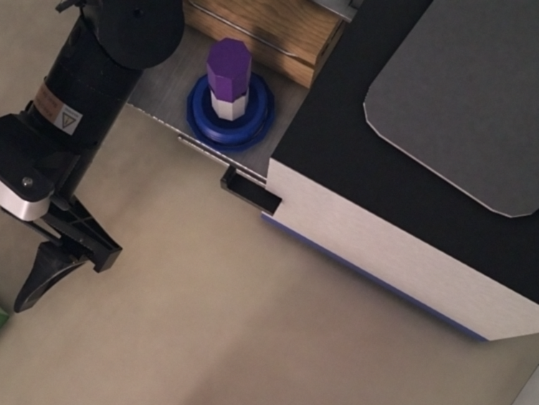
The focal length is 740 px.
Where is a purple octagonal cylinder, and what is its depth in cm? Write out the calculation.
Location: (221, 70)
Edges: (207, 69), (250, 71)
Size in the image = sqrt((250 - 207)**2 + (71 - 69)**2) = 43 px
True size ~ 3.0 cm
Distance = focal length * true size / size in the image = 740 * 3.0 / 43 = 51.6 cm
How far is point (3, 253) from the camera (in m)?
0.633
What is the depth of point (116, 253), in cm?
54.1
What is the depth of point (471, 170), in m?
0.434
